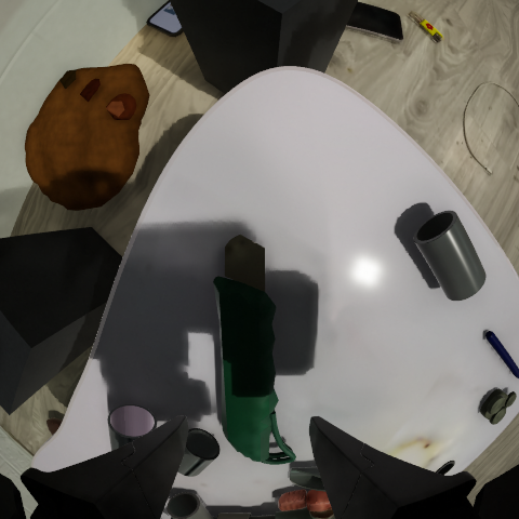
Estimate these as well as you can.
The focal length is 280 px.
The lateral shift required before the jaws line up with the orange-brown lumpy toy is 23.5 cm left.
The green utility knife sits 14.4 cm from the camera.
Projected onto the approach axis, the distance from the fingertips to the orange-brown lumpy toy comes to 23.5 cm.
The gripper's remaining advance to be level with the short grey coupler is 2.0 cm.
Centering the tool tip on the blue pen calls for a sideways translation of 22.3 cm right.
Along where the gripper points, the separation between its tips and the spot at [258, 353] is 3.6 cm.
Expressed in the hand's own frame, the displacement to the spot at [210, 43] is 4.5 cm left, 29.4 cm up and 17.8 cm forward.
On the wrist cam picture, the green utility knife is away from where the fingers aim, vertically, by 3.0 cm up.
